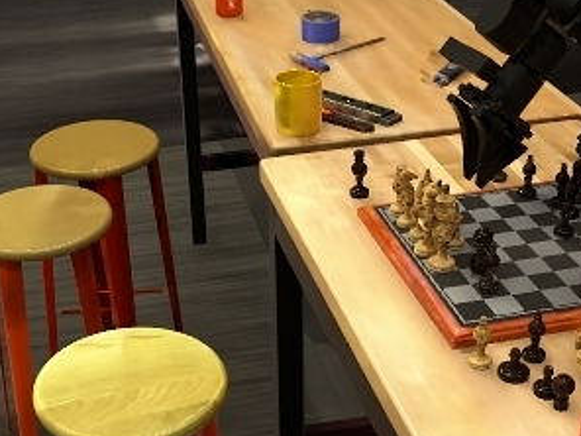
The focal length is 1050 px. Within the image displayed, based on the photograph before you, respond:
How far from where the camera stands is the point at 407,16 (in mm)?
2521

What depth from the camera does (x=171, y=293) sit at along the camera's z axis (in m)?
2.98

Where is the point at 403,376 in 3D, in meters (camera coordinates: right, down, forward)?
(0.135, 0.190, 1.265)

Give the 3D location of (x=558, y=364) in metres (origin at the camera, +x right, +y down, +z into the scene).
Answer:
(0.322, 0.177, 1.284)

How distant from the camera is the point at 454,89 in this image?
209.6 cm

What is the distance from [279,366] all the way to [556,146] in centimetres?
63.5

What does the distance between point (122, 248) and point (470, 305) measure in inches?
56.76

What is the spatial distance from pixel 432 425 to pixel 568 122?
0.92 metres

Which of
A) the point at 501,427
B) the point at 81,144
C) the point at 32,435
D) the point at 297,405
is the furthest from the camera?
the point at 81,144

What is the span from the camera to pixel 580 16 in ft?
4.35

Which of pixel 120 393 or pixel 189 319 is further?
pixel 189 319

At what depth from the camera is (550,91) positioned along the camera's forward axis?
2075mm

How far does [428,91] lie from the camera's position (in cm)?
209.0

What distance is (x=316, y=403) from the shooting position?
2809mm

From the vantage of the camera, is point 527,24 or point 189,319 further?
point 189,319

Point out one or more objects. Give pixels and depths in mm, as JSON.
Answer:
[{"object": "yellow mug", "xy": [297, 95], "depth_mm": 1855}]

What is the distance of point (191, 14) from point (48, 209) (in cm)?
81.0

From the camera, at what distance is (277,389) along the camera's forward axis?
2.00 metres
